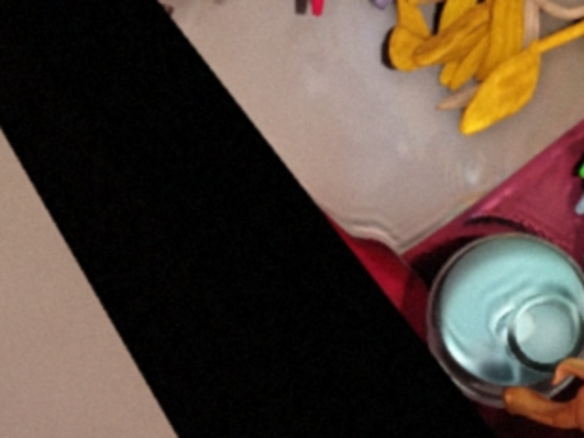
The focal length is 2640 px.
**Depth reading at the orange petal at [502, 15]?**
1.29 meters

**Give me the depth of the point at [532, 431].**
1.29 meters

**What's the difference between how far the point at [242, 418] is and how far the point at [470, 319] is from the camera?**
0.84 meters

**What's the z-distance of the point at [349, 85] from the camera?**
1.31 meters

